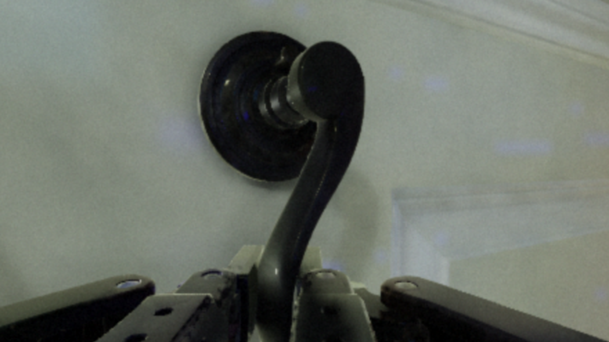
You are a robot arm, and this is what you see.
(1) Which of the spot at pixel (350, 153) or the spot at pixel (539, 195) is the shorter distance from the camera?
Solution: The spot at pixel (350, 153)
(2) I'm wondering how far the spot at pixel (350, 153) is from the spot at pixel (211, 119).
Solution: Roughly 61 mm
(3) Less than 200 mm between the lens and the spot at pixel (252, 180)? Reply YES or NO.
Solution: YES
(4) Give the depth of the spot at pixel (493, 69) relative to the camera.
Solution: Roughly 223 mm
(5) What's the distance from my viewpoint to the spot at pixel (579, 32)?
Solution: Roughly 315 mm
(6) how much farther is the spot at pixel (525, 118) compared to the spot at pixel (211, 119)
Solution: Roughly 110 mm
